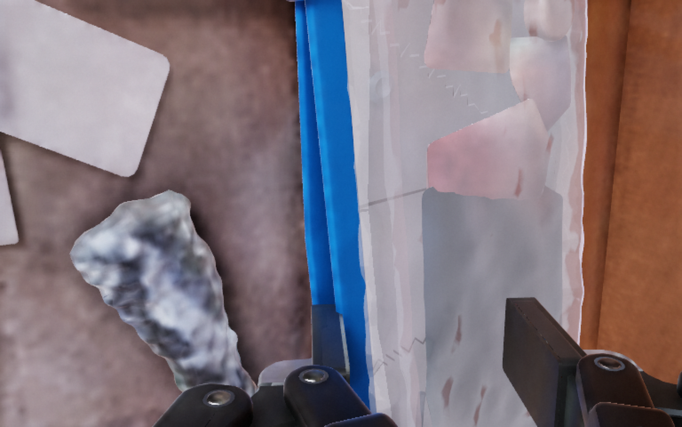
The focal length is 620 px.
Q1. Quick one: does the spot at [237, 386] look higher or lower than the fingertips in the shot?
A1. lower

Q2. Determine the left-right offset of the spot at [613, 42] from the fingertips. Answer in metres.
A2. 0.088 to the right

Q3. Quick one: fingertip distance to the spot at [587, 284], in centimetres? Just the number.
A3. 12.1

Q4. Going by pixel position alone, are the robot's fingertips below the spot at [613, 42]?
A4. yes

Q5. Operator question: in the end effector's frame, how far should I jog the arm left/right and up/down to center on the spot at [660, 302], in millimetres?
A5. 106 to the right / 19 down

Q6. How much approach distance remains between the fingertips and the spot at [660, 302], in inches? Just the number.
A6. 2.3

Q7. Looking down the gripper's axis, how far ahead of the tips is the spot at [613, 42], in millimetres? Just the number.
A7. 84

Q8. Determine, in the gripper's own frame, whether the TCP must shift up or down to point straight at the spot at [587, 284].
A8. down

